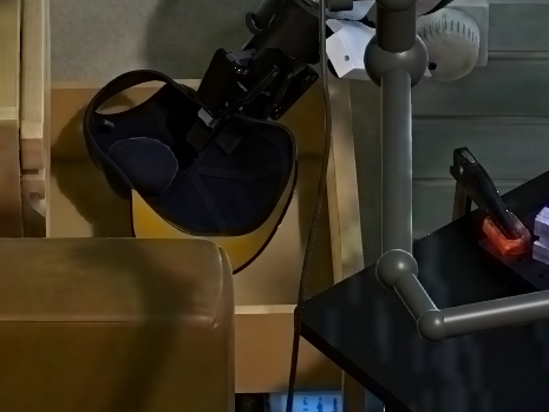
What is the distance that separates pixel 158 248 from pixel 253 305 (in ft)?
1.33

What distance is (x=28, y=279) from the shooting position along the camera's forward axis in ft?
11.10

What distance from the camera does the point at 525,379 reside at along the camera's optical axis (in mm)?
3225

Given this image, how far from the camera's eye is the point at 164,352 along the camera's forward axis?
337.2 centimetres

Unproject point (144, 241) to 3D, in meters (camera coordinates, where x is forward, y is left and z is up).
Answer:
(3.421, 0.106, -0.029)

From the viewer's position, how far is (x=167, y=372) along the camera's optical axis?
3386 millimetres

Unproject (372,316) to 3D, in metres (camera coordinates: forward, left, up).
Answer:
(3.281, -0.077, -0.087)

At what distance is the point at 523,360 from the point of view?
3.24 meters

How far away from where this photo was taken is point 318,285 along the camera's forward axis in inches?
150.71

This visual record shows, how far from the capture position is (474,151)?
3950mm

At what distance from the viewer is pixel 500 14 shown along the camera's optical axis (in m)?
3.85

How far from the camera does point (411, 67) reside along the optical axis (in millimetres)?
2865

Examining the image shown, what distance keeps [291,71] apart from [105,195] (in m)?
0.25

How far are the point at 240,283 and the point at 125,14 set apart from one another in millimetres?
333

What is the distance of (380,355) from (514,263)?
0.14 metres

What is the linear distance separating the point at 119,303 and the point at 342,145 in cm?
50.2

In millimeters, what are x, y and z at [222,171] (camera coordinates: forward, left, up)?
(3827, 47, 31)
